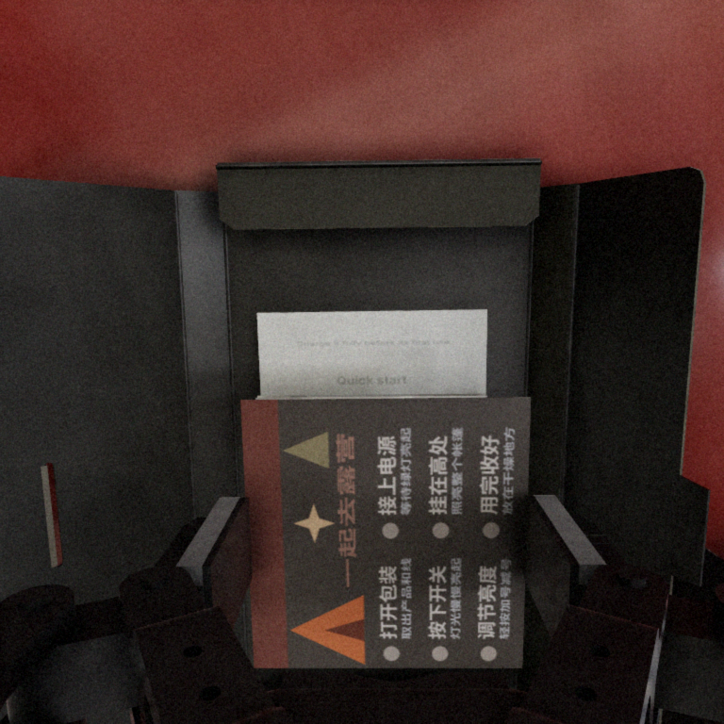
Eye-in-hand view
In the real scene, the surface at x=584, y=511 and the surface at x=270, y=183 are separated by 132 mm, point to point.
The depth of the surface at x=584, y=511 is 180 mm.
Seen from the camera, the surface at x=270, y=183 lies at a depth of 172 mm.
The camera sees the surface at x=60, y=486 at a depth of 162 mm.
